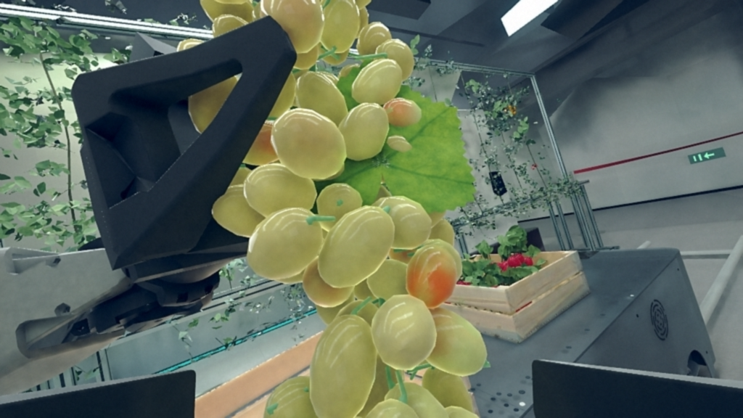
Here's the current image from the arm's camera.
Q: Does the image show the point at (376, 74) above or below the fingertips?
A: above
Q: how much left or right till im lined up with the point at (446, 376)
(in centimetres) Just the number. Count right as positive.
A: 3
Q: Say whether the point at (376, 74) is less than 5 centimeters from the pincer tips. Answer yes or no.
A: no
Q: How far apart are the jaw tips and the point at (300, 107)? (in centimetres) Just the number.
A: 10
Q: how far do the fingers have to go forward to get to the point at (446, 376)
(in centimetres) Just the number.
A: 4
